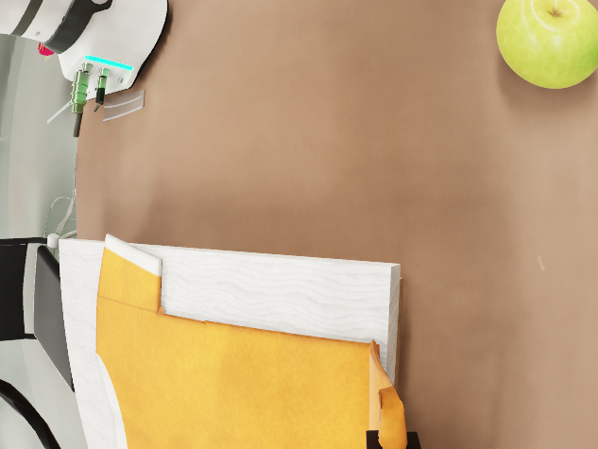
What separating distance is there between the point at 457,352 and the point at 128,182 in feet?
1.559

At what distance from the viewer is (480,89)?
0.935 feet

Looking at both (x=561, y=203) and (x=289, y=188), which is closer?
(x=561, y=203)

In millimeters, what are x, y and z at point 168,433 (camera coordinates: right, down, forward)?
(-139, 203, 337)

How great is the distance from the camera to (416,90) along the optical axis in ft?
1.032

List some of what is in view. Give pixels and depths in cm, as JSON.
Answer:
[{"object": "board", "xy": [305, 289], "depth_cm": 25.6}, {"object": "green apple", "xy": [549, 48], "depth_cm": 19.8}]

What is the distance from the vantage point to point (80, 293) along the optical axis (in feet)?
1.398

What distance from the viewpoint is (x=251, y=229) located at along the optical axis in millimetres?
405

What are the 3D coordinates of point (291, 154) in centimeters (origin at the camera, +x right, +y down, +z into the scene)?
(-0.8, -6.9, 38.0)

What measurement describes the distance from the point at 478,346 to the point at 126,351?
0.342 metres

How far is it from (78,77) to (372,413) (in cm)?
56.8

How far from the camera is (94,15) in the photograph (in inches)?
15.87

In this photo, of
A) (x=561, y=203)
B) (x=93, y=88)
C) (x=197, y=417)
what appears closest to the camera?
(x=561, y=203)

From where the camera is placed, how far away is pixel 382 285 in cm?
22.8

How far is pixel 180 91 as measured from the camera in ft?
1.546

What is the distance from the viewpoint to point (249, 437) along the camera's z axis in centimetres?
28.0

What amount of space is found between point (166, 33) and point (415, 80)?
14.83 inches

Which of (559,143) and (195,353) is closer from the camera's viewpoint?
(559,143)
